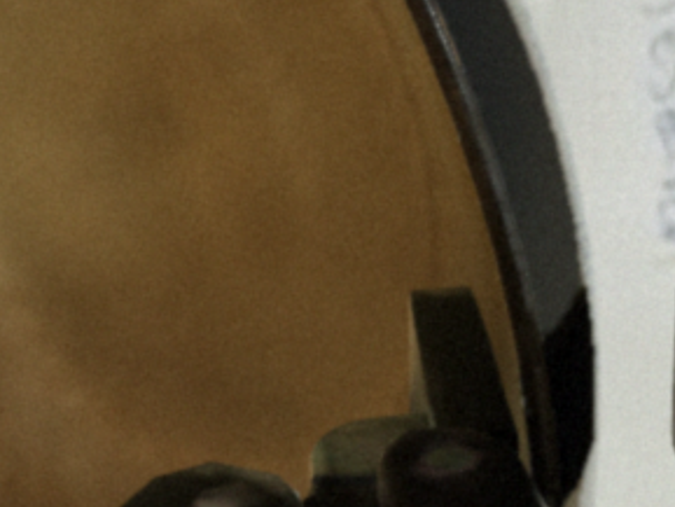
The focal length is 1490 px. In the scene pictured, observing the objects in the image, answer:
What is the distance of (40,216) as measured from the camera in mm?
250

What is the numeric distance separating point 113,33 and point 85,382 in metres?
0.06

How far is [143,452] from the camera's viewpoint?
0.813ft

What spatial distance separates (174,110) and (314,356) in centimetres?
4.2

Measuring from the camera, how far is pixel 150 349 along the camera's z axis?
243mm

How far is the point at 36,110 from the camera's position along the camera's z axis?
242 mm

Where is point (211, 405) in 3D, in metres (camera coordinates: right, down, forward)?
(-0.020, 0.024, 0.237)

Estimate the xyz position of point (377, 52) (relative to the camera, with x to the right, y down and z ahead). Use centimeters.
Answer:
(0.5, -2.6, 18.9)

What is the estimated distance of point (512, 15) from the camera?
0.437ft

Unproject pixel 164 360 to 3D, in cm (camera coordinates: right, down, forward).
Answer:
(-2.8, 1.7, 24.1)

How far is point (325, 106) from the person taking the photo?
200mm

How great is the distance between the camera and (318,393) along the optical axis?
0.22m

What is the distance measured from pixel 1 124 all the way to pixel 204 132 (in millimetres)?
48

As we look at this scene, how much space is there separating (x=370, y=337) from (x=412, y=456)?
8.3 centimetres

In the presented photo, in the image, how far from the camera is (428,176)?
0.622 ft

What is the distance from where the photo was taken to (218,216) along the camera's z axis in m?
0.22

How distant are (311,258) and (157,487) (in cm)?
9.3
